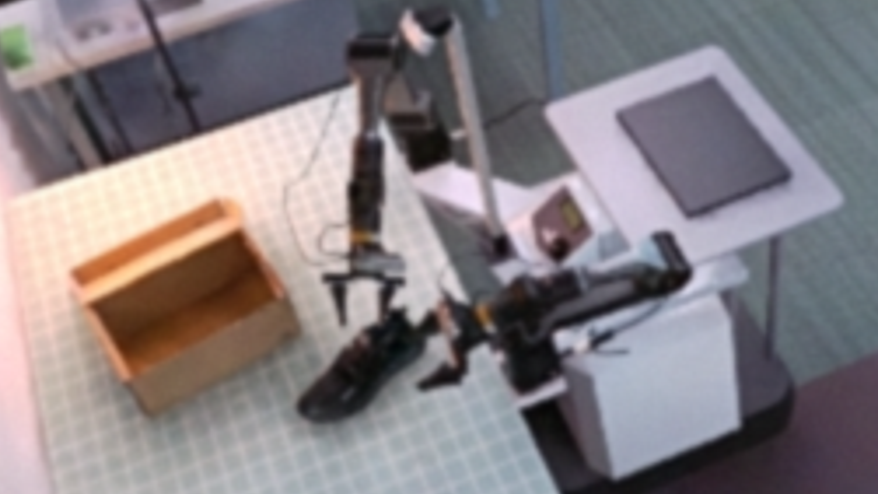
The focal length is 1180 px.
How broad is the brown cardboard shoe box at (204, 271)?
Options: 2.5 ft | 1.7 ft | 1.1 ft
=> 1.1 ft
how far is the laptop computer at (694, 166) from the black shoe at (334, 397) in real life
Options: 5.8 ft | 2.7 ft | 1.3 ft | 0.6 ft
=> 2.7 ft
